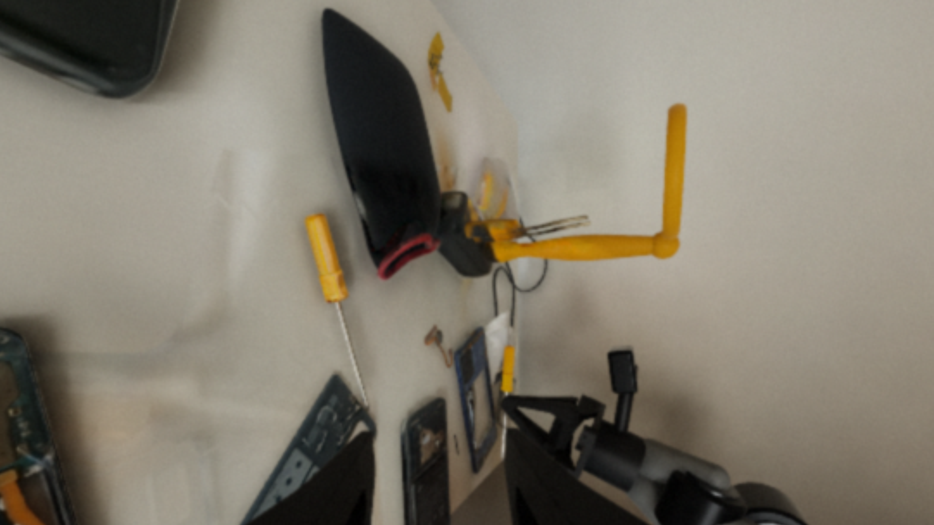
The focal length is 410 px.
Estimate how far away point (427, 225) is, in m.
0.301
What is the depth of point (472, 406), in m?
0.462
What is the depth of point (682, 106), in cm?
29.5
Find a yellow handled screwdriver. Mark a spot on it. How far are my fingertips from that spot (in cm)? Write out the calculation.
Where the fingertips would meet: at (439, 449), depth ≈ 11.1 cm
Yellow handled screwdriver: at (327, 259), depth ≈ 24.4 cm
Ahead = object depth - fingertip depth = 24.4 - 11.1 = 13.3 cm
Right of the fingertips ≈ -6.3 cm
Down from the fingertips ≈ -6.5 cm
Total distance = √(ahead² + right² + down²) = √(13.3² + (-6.3)² + (-6.5)²) = 16.1 cm
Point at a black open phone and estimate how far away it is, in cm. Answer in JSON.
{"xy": [420, 446], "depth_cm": 34.9}
